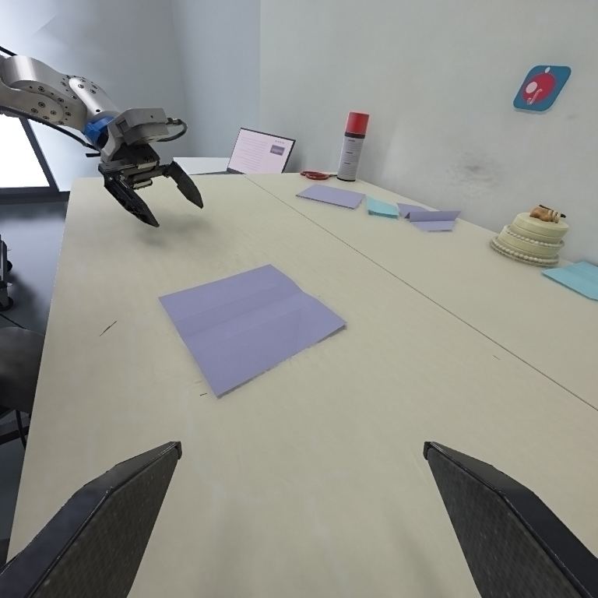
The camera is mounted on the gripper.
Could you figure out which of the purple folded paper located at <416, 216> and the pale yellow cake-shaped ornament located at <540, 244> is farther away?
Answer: The purple folded paper.
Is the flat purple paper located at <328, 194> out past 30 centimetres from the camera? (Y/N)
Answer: Y.
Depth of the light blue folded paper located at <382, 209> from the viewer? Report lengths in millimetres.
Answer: About 595 millimetres.
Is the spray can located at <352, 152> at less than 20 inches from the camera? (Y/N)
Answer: N.
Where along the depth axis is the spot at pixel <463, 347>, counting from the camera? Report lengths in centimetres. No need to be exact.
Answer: About 27 centimetres.
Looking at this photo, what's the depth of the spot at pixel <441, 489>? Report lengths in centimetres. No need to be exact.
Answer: About 7 centimetres.
